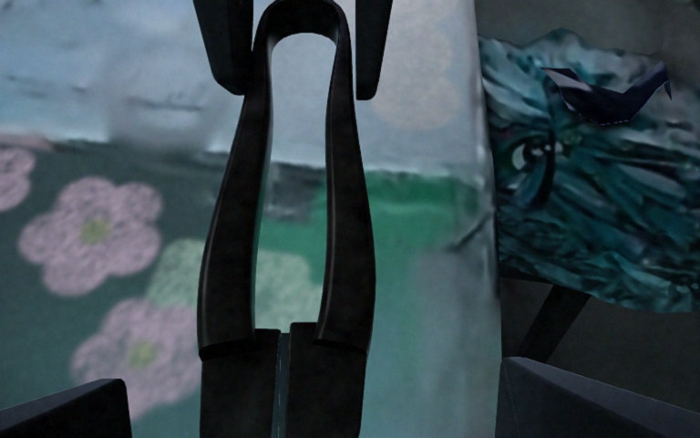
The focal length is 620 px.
More than 720 mm between the camera and pixel column 649, row 53?
Yes.
More than 300 mm between the camera and the dark navy fabric strip at column 573, row 95?
Yes.
More than 240 mm between the camera and pixel column 521, row 140?
Yes.
